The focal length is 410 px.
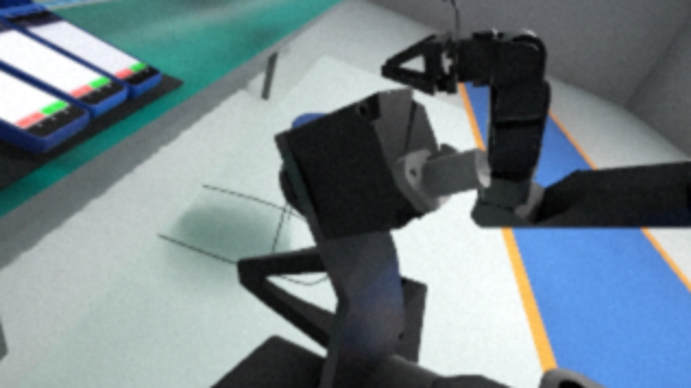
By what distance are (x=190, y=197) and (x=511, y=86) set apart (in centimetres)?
130.1

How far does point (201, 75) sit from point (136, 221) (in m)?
0.84

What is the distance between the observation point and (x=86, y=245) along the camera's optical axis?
1.24 meters

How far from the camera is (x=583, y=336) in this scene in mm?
1581

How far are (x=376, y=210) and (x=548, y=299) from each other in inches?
75.79

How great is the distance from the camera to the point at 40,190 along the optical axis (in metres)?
0.39

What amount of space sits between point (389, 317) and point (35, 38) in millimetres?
614

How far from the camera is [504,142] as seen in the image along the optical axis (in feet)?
1.98

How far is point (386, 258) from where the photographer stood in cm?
10.4

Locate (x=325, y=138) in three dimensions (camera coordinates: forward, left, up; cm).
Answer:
(7.9, 0.3, 1.0)

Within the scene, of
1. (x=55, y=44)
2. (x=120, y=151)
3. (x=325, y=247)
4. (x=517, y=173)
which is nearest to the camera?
(x=325, y=247)

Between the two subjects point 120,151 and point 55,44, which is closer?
point 120,151

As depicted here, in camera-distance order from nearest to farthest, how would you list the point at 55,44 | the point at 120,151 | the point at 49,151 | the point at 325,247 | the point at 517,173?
the point at 325,247 < the point at 49,151 < the point at 120,151 < the point at 55,44 < the point at 517,173

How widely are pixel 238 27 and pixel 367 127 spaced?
1.06 meters

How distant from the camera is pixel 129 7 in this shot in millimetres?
888

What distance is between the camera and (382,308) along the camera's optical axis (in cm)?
10.8

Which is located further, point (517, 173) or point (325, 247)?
point (517, 173)

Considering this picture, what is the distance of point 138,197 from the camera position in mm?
1476

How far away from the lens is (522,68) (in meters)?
0.52

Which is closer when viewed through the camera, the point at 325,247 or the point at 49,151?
the point at 325,247

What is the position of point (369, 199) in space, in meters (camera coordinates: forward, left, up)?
(0.078, -0.005, -0.001)

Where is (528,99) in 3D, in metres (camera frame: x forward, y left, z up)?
(0.540, -0.245, 0.123)

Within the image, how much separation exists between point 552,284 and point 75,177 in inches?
75.64
